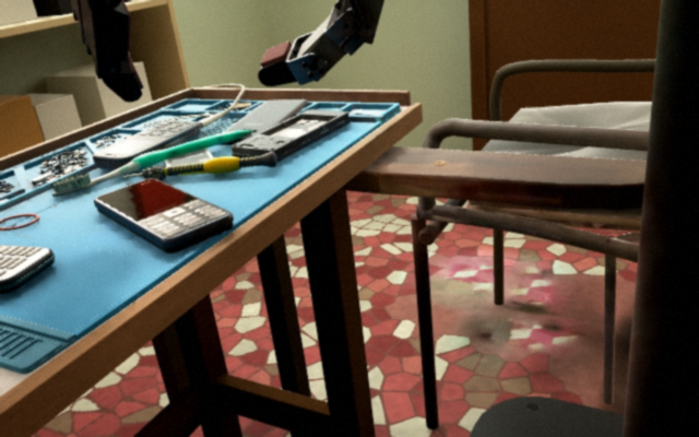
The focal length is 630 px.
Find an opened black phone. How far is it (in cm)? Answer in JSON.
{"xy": [309, 131], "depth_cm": 56.7}
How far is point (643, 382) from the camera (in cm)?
33.7
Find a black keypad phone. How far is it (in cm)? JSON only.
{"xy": [168, 212], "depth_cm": 42.7}
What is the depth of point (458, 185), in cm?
53.3
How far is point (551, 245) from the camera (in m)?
1.933
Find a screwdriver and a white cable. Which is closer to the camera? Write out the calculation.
Screwdriver: at (206, 168), depth ≈ 51.8 cm
White cable: at (210, 118), depth ≈ 65.6 cm
Depths: 51.8 < 65.6
Closer: screwdriver
